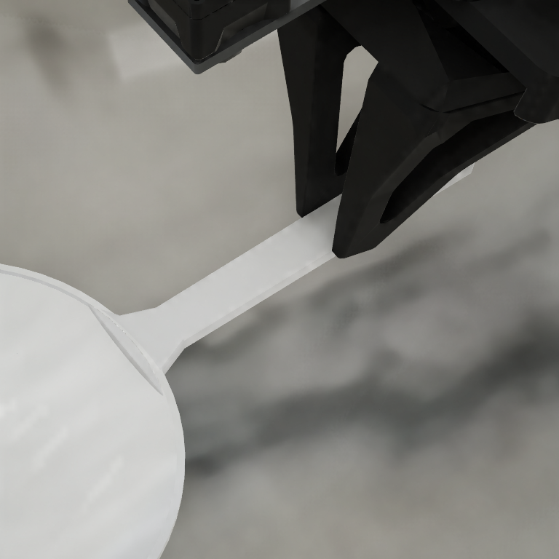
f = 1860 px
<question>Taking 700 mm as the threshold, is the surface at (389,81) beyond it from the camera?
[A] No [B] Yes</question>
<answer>[A]</answer>
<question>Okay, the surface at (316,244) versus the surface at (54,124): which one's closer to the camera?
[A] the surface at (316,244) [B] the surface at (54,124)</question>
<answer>[A]</answer>
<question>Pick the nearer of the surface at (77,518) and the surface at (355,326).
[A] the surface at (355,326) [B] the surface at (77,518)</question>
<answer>[B]</answer>
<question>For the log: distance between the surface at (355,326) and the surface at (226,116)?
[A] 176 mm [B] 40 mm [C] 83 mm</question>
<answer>[C]</answer>
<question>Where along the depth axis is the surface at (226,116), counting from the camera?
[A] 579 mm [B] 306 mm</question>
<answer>[A]</answer>
